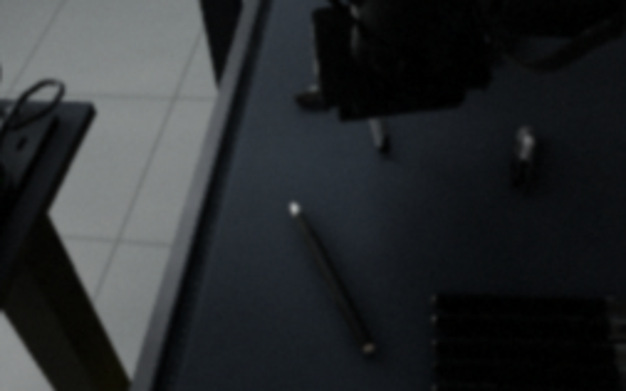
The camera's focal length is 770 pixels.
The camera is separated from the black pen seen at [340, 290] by 494 millimeters.
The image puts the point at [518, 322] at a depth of 469 millimeters.
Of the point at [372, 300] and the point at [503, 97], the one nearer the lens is the point at [372, 300].
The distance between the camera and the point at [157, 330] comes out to 503 millimeters.
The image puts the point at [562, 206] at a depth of 544 millimeters.
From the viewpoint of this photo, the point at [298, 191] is 574 millimeters away.
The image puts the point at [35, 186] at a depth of 564 millimeters.
